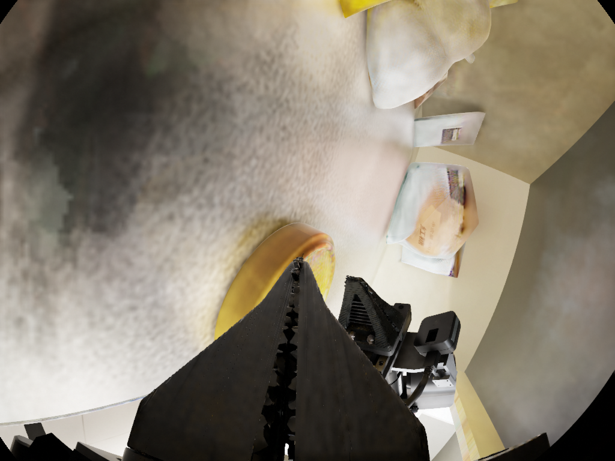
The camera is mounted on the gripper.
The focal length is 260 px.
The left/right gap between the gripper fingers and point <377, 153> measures 7.4 cm right.
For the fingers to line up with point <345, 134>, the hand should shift 2.6 cm right.
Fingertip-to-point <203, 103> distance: 7.3 cm.
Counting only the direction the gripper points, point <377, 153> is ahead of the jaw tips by 20.4 cm.
